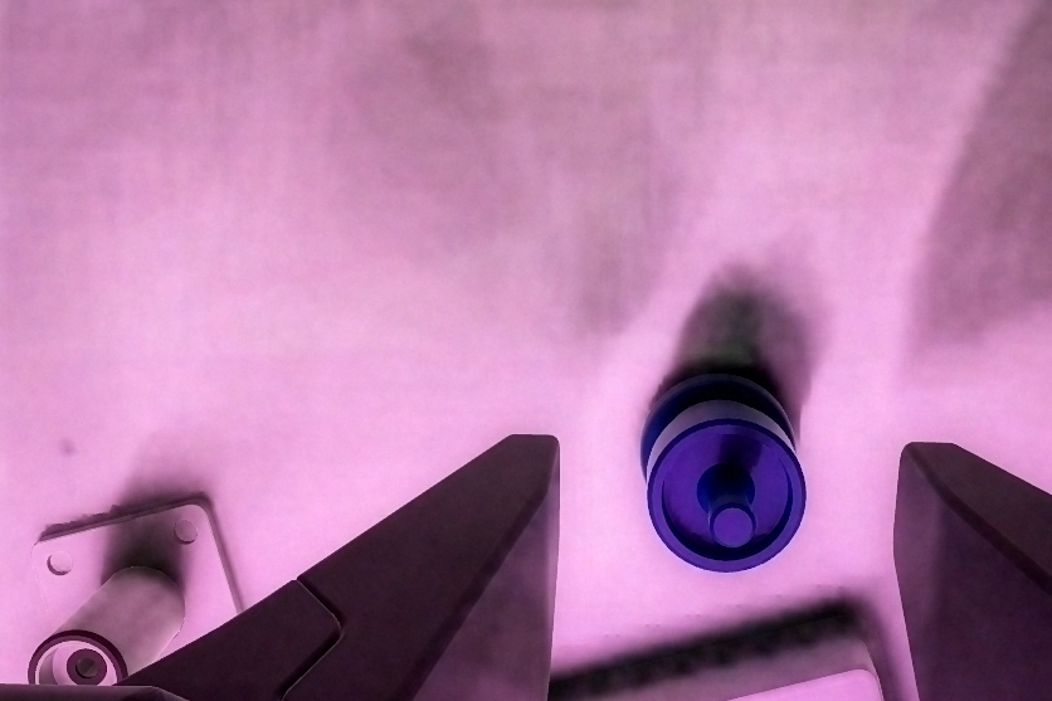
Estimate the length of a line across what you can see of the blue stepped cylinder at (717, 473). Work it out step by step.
Physical span ≈ 1.3 cm
Opposite edges: (646, 490), (796, 455)
Span in the image = √((796 − 646)² + (490 − 455)²) = 154 px
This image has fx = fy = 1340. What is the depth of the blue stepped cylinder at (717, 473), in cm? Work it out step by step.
Distance from the camera = focal length × physical span ÷ span in the image = 1340 × 1.3 ÷ 154 = 11.3 cm
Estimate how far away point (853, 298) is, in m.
0.126
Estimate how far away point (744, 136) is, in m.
0.124
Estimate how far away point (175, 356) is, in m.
0.127
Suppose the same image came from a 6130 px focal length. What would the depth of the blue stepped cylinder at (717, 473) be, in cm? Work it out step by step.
Distance from the camera = focal length × physical span ÷ span in the image = 6130 × 1.3 ÷ 154 = 51.7 cm
